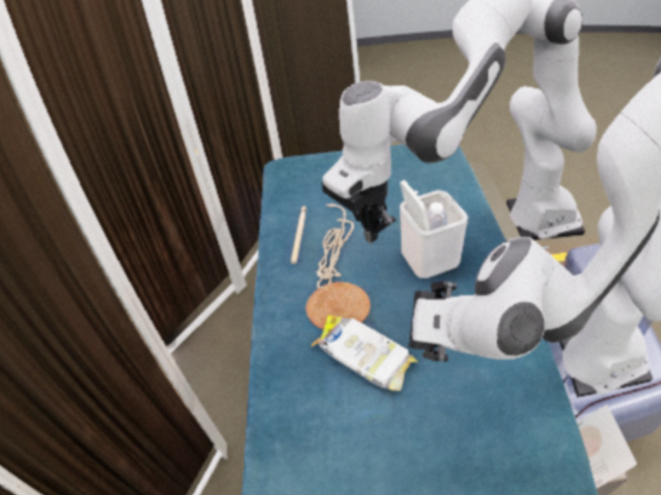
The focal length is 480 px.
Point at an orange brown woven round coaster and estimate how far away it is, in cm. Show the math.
Location: (347, 303)
Edge pixels: (307, 309), (369, 298)
Apparent size = √((369 − 307)² + (309 − 298)²) = 63 px
Real size ≈ 15.9 cm
Distance from the camera = focal length × real size / apparent size = 480 × 15.9 / 63 = 121.1 cm
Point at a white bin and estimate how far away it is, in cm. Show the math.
Location: (446, 247)
Edge pixels: (434, 191), (434, 274)
Apparent size = 274 − 191 = 83 px
Real size ≈ 21.5 cm
Distance from the camera = focal length × real size / apparent size = 480 × 21.5 / 83 = 124.3 cm
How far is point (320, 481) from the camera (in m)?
0.840
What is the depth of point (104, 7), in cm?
128.4
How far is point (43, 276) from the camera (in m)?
0.816
